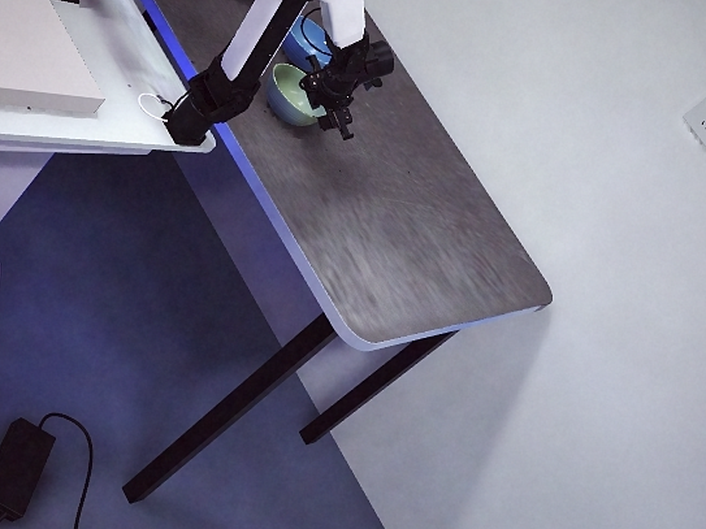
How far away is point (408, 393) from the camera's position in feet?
8.504

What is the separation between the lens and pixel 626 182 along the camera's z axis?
2230 millimetres

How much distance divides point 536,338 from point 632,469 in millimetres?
354

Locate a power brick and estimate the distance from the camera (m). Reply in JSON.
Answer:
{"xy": [22, 447], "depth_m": 2.045}

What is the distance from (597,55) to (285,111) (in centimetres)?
73.4

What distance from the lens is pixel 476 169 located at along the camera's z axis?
2.439 metres

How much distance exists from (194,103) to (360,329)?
0.456 metres

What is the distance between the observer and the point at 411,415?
2.592 meters

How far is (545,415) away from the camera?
237.7 cm

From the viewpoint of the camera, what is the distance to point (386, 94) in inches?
93.34

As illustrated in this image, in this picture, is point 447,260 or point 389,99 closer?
point 447,260

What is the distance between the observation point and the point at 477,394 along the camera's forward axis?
2477mm

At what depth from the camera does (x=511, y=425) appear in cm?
243.0

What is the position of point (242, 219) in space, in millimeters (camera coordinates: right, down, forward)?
(-302, -124, 2874)

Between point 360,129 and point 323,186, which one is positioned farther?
point 360,129

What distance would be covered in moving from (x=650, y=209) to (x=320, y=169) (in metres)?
0.726

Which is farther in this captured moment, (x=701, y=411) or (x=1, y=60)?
(x=701, y=411)

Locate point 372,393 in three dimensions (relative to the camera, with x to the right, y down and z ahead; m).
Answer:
(0.047, 0.310, 2.518)
